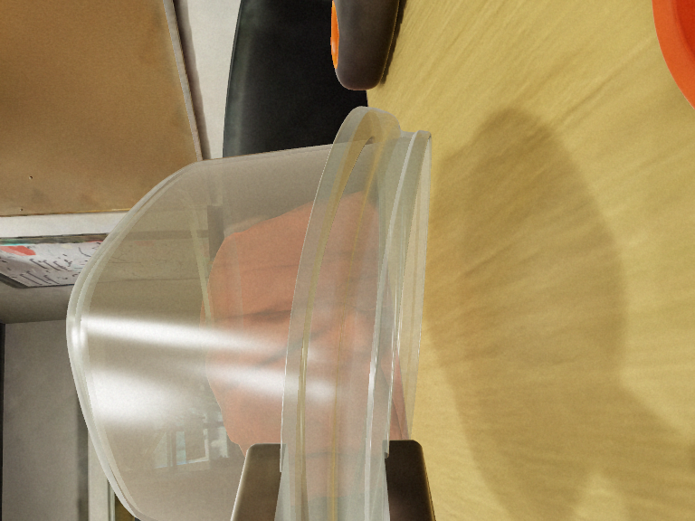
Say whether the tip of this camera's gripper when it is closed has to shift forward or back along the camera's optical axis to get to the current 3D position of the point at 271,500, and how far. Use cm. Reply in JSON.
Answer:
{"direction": "back", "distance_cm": 2.0}

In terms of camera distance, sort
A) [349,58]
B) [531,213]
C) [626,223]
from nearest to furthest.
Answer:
[626,223] < [531,213] < [349,58]

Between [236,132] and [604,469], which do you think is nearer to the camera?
[604,469]

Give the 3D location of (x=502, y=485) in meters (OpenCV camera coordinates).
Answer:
(0.052, 0.075, 0.200)

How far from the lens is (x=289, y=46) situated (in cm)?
54.8

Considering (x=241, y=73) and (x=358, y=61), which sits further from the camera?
(x=241, y=73)

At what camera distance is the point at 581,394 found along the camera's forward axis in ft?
0.493

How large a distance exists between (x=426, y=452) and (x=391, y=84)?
0.178 m

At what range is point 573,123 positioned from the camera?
5.72 inches

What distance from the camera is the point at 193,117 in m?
1.755

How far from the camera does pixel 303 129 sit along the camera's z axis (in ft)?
1.888

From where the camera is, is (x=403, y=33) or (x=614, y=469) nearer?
(x=614, y=469)

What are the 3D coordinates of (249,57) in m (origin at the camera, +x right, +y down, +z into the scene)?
(-0.091, -0.188, 0.551)

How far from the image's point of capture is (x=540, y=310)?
0.167 meters

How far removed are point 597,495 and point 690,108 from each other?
93mm

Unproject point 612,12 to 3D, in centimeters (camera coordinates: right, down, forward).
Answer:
(5.7, -5.3, 12.8)

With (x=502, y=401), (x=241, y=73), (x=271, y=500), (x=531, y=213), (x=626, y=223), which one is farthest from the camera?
(x=241, y=73)

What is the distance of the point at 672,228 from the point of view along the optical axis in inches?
4.54

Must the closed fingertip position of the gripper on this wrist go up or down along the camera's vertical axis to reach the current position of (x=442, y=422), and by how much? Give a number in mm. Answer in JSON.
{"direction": "down", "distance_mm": 27}

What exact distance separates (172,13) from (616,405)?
52.14 inches

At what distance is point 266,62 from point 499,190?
16.45 inches

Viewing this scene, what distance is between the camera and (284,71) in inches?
21.91

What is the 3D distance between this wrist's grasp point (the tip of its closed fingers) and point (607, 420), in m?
0.069

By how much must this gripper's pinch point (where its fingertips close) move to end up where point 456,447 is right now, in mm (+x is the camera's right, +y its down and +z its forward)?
(46, 33, 127)

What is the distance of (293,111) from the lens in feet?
1.871

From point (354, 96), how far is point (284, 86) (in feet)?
0.219
